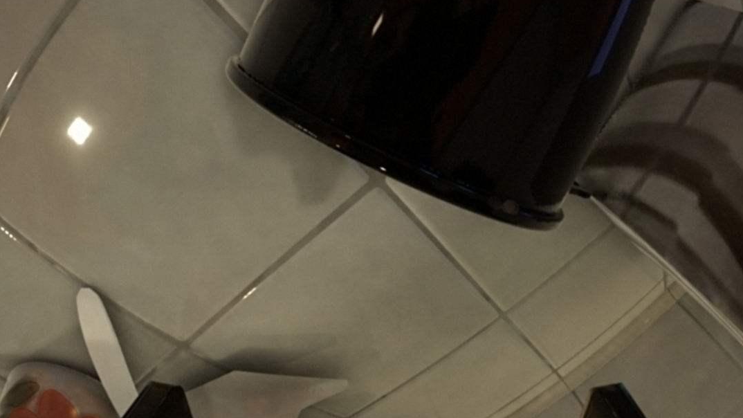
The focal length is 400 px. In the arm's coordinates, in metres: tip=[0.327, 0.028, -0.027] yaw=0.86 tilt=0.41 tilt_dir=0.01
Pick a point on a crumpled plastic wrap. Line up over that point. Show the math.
Crumpled plastic wrap: pixel (234, 403)
Spot straight below the gripper: (331, 231)
Gap right in the picture ≈ -0.056 m
Gap up in the picture ≈ -0.080 m
Picture right, in the arm's axes = (cos(yaw), sin(yaw)) = (cos(0.86), sin(0.86)) = (0.652, 0.758)
Picture up, in the arm's axes = (-sin(yaw), cos(yaw)) = (-0.758, 0.652)
Move = gap right × picture right + gap up × picture up = -0.056 × (0.652, 0.758) + (-0.080) × (-0.758, 0.652) = (0.024, -0.095) m
New position = tip + move = (0.327, 0.028) + (0.024, -0.095) = (0.351, -0.067) m
Distance to move = √(0.024² + (-0.095)²) = 0.098 m
Lined up to begin with (within 0.02 m)? 0.098 ≥ 0.02, so no
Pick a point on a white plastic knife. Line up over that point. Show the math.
White plastic knife: pixel (90, 323)
Spot straight below the gripper: (331, 231)
Gap right in the picture ≈ -0.104 m
Gap up in the picture ≈ -0.023 m
Picture right, in the arm's axes = (cos(yaw), sin(yaw)) = (cos(0.86), sin(0.86)) = (0.652, 0.758)
Picture up, in the arm's axes = (-sin(yaw), cos(yaw)) = (-0.758, 0.652)
Move = gap right × picture right + gap up × picture up = -0.104 × (0.652, 0.758) + (-0.023) × (-0.758, 0.652) = (-0.050, -0.094) m
New position = tip + move = (0.327, 0.028) + (-0.050, -0.094) = (0.277, -0.066) m
Distance to move = √((-0.050)² + (-0.094)²) = 0.106 m
Lined up to begin with (within 0.02 m)? 0.106 ≥ 0.02, so no
